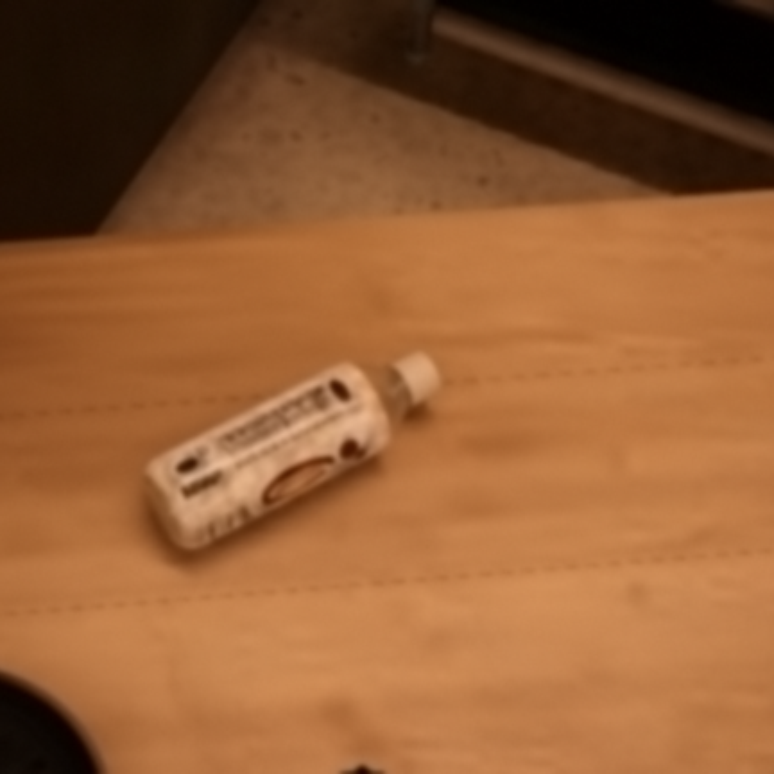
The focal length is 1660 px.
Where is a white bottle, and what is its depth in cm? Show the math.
Position in the image: (321, 425)
Endpoints: (154, 514), (406, 383)
Apparent size = √((406 - 154)² + (514 - 383)²) = 284 px
Physical size ≈ 18.9 cm
Distance from the camera = focal length × physical size / apparent size = 1660 × 18.9 / 284 = 110.5 cm
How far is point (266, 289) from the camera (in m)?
1.21
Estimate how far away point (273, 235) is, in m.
1.24
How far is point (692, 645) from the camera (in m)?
1.06
